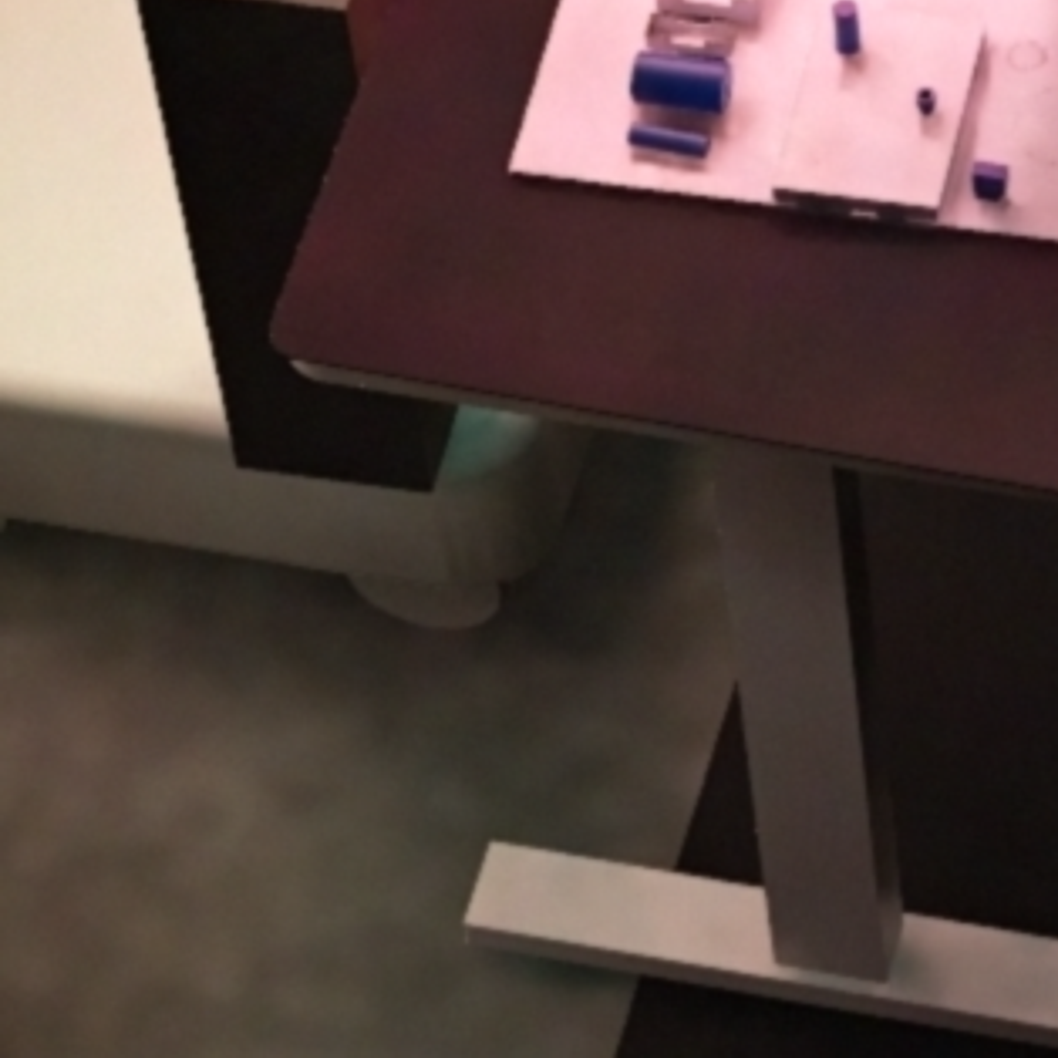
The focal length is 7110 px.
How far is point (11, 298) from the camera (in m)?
5.027
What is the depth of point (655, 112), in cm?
442.8
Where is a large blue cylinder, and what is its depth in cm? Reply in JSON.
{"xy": [672, 79], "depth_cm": 440.5}
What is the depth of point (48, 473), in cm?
504.1
